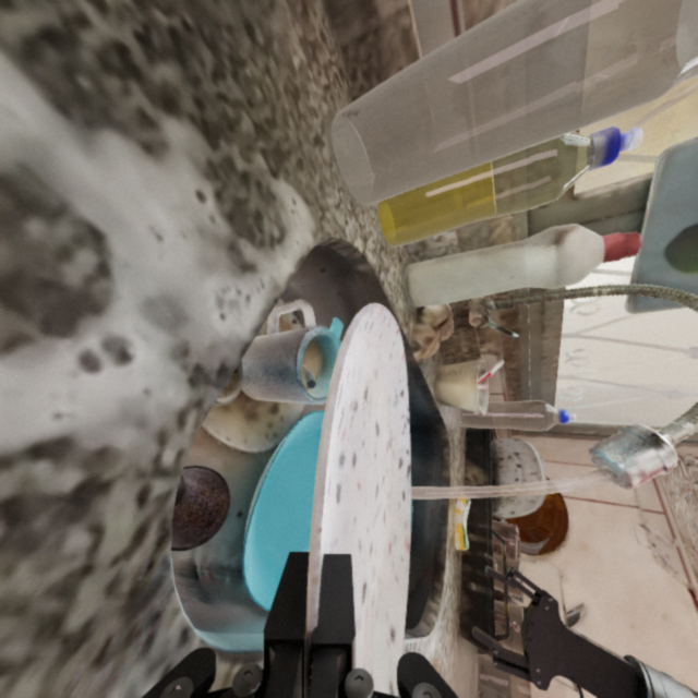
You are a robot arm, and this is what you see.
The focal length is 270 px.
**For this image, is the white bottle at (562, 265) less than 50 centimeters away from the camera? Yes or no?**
Yes.

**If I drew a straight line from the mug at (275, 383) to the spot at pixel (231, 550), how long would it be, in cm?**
19.0

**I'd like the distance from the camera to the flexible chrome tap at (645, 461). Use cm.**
22.9

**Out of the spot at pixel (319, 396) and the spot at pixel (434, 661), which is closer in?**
spot at pixel (319, 396)

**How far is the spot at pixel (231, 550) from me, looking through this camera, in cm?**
29.4

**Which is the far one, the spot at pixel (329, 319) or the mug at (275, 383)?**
spot at pixel (329, 319)

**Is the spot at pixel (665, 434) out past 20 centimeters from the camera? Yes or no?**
Yes.

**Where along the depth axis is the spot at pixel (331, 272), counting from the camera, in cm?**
32.3

